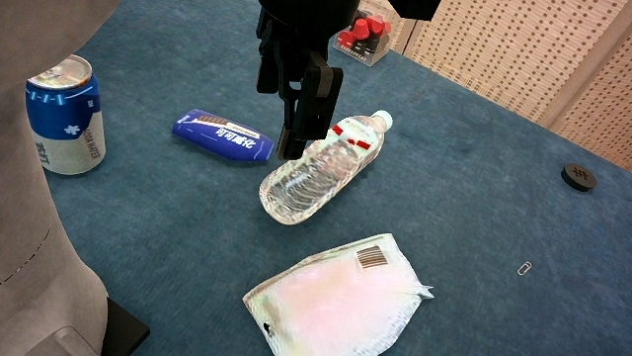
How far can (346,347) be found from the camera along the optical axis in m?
0.370

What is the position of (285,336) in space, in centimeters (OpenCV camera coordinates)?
(-2.7, 14.0, 36.3)

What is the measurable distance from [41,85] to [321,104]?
10.28 inches

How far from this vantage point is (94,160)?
0.442 metres

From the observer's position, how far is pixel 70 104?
0.382m

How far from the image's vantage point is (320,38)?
28.8 centimetres

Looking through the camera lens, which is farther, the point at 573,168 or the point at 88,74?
the point at 573,168

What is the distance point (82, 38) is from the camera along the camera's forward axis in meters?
0.103

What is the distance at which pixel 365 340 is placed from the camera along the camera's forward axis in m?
0.380

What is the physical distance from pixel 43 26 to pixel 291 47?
0.768 ft

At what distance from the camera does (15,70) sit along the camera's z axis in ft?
0.305

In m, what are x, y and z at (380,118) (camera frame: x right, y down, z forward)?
(0.089, -0.082, 0.569)

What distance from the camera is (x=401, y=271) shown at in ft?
1.455

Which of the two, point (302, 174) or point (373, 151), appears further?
point (373, 151)

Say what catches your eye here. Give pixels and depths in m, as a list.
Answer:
- plastic water bottle [334,159]: 0.464 m
- blue snack package [217,139]: 0.497 m
- dark round disc [589,182]: 0.640 m
- white plastic packet [323,318]: 0.374 m

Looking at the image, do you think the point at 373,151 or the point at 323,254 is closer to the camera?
the point at 323,254

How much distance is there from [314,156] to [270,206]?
0.073 m

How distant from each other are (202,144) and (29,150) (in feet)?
0.975
